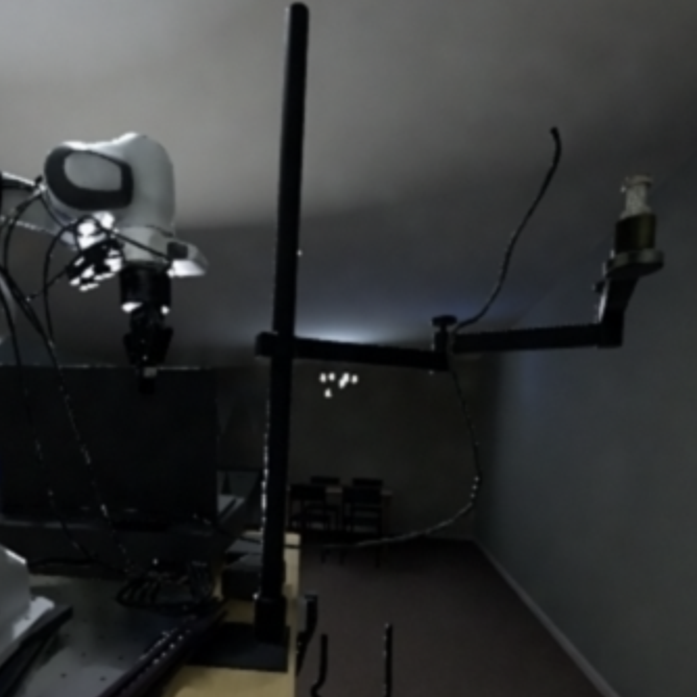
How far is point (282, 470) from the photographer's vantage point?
1.589 feet

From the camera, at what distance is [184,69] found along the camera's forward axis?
5.067 feet

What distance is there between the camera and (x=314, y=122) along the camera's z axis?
1845 mm

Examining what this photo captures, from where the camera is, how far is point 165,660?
321 millimetres

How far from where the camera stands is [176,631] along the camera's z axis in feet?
1.24

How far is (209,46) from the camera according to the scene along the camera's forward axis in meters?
1.49

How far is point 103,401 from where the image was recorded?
66.1 centimetres

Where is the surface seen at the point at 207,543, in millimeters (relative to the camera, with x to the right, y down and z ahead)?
(-242, 321, 608)

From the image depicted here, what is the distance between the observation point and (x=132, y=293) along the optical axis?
0.60 metres

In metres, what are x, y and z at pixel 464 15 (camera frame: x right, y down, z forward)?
(0.229, -0.832, 1.537)

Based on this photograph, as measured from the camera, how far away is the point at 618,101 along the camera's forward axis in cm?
195.0

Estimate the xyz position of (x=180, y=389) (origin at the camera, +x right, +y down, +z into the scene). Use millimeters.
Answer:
(-302, 82, 681)
